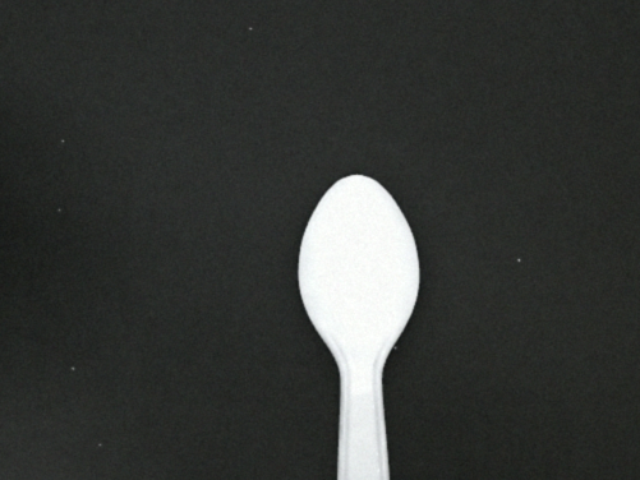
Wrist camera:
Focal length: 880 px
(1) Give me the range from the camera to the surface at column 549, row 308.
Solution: About 22.2 cm from the camera.
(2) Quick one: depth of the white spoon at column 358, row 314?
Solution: Somewhere near 21.3 cm.
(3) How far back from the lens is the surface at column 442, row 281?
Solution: It's about 22.6 cm away.
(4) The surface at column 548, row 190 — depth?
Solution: Somewhere near 23.7 cm.
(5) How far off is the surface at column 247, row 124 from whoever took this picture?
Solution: Looks like 24.9 cm.
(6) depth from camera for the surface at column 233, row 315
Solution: I'd say 22.4 cm.
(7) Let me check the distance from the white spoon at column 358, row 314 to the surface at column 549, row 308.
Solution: 5.0 cm or so.
